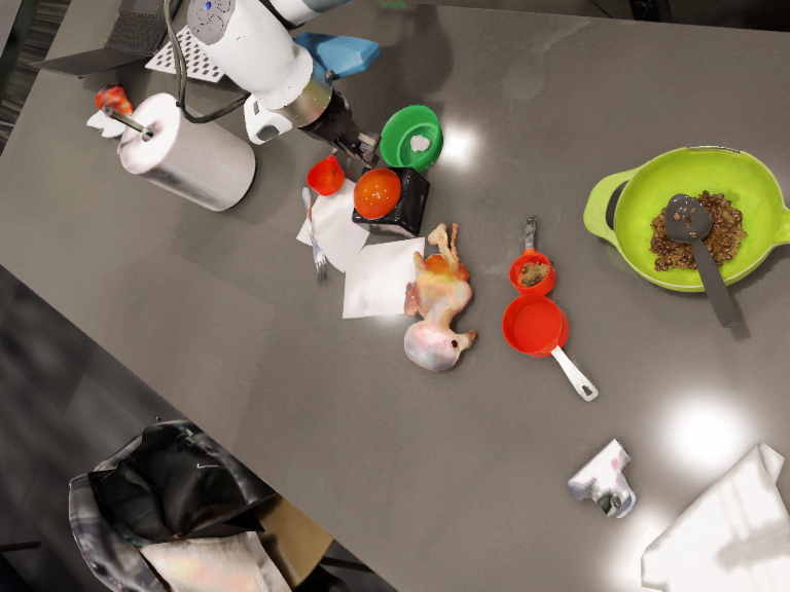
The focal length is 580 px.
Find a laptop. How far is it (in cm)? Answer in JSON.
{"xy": [144, 24], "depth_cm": 166.0}
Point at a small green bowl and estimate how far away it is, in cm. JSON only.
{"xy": [425, 123], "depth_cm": 107.0}
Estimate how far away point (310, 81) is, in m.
0.709
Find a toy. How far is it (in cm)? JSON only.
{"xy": [434, 337], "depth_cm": 88.8}
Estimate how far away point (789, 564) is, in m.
0.658
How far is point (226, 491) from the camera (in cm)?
110.4
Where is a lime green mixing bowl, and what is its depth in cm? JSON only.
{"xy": [631, 224], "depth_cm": 80.4}
